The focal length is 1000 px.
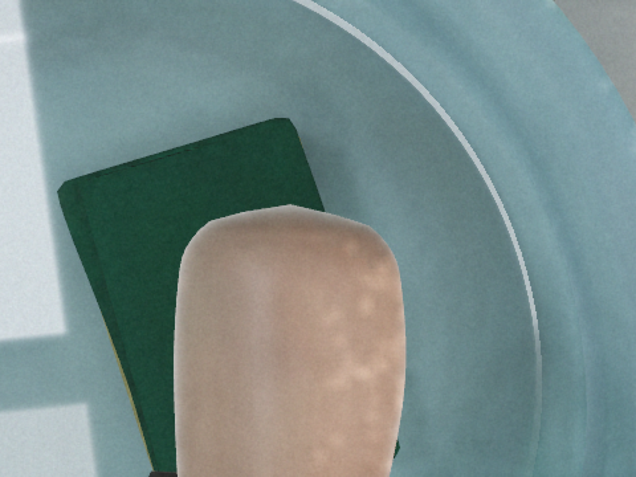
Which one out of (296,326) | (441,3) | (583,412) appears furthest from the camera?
(583,412)

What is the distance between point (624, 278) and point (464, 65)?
0.05 m

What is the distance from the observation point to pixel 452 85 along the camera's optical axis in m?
0.21

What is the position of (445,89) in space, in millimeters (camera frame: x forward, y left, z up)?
(221, -28, 33)

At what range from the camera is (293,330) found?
0.396 ft

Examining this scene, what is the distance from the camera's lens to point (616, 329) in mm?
201

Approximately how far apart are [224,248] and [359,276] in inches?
0.67

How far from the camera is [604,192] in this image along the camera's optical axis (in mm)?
191

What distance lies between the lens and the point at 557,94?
18.9 cm

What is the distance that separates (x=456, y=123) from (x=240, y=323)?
0.407 feet

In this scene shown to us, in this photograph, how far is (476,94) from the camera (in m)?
0.21

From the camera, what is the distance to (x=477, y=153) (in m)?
0.23

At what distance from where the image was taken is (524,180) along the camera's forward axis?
213 millimetres

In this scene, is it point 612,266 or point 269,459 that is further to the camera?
point 612,266

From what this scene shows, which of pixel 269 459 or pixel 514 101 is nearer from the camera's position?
pixel 269 459

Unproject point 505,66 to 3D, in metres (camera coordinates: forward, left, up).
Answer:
(0.193, -0.036, 0.033)

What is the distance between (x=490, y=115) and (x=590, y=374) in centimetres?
5.9
